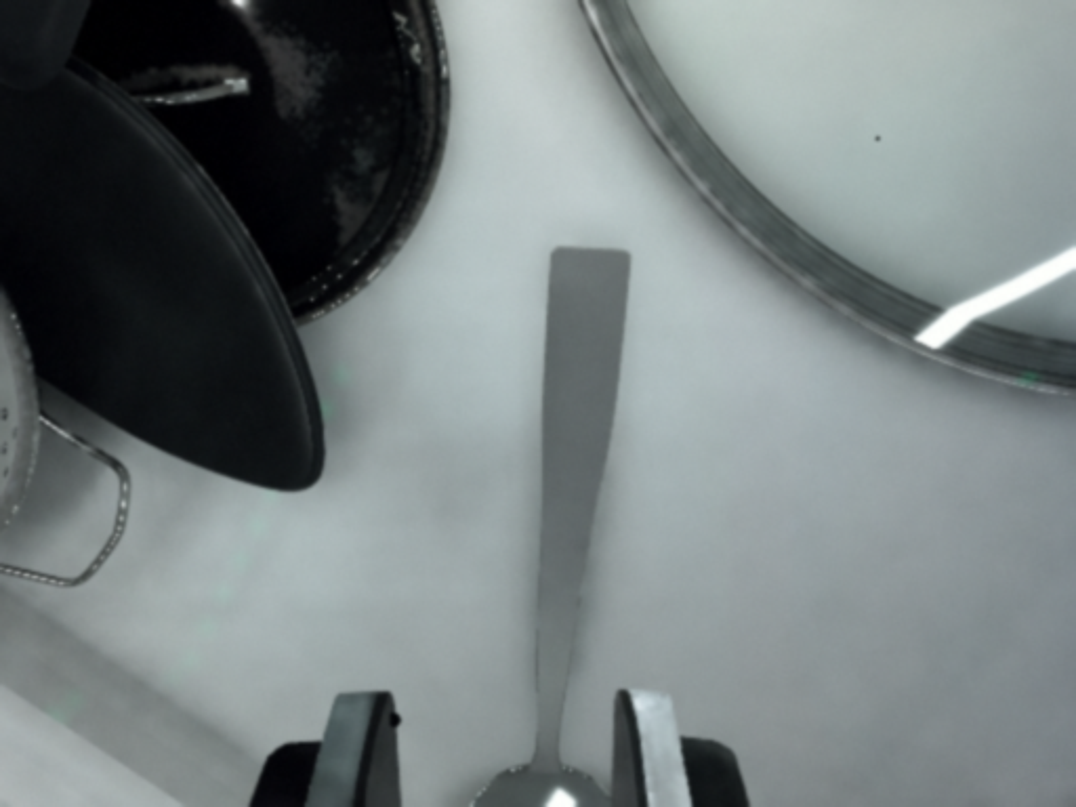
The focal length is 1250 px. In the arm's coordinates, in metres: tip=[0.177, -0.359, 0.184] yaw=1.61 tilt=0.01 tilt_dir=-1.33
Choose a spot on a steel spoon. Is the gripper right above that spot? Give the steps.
Steel spoon: at (570, 490)
Where the gripper would land: (522, 396)
Error right in the image ≈ 0.009 m
Error up in the image ≈ -0.018 m
Image right, in the arm's axes = (cos(yaw), sin(yaw)) = (cos(1.61), sin(1.61)) = (-0.039, 0.999)
Image up, in the arm's axes = (-sin(yaw), cos(yaw)) = (-0.999, -0.039)
Move = error right × image right + error up × image up = 0.009 × (-0.039, 0.999) + (-0.018) × (-0.999, -0.039) = (0.018, 0.010) m
Target = tip + move = (0.177, -0.359) + (0.018, 0.010) = (0.195, -0.349) m
Distance to move = √(0.018² + 0.010²) = 0.021 m
Lined up (within 0.02 m)? 0.021 ≥ 0.02, so no
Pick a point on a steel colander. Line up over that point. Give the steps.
Steel colander: at (28, 406)
Where the gripper would land: (522, 396)
Error right in the image ≈ -0.084 m
Error up in the image ≈ 0.014 m
Image right, in the arm's axes = (cos(yaw), sin(yaw)) = (cos(1.61), sin(1.61)) = (-0.039, 0.999)
Image up, in the arm's axes = (-sin(yaw), cos(yaw)) = (-0.999, -0.039)
Move = error right × image right + error up × image up = -0.084 × (-0.039, 0.999) + 0.014 × (-0.999, -0.039) = (-0.011, -0.084) m
Target = tip + move = (0.177, -0.359) + (-0.011, -0.084) = (0.166, -0.443) m
Distance to move = √((-0.011)² + (-0.084)²) = 0.085 m
Lined up before the move (within 0.02 m)? 0.085 ≥ 0.02, so no
